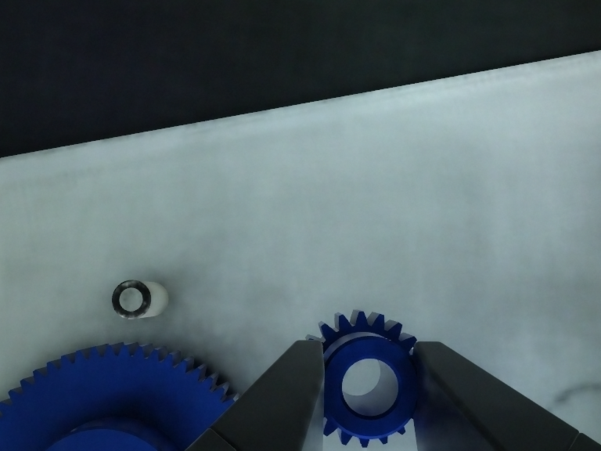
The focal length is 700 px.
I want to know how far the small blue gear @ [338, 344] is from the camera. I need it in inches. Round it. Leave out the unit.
4
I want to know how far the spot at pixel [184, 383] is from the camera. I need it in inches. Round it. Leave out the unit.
6
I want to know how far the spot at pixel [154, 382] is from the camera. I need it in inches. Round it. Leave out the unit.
6
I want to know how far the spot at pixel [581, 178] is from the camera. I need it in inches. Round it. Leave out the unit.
6
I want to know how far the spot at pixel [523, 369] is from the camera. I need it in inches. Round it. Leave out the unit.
6
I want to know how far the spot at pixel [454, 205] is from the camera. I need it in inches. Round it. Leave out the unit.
6
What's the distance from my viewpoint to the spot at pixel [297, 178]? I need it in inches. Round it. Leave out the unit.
6
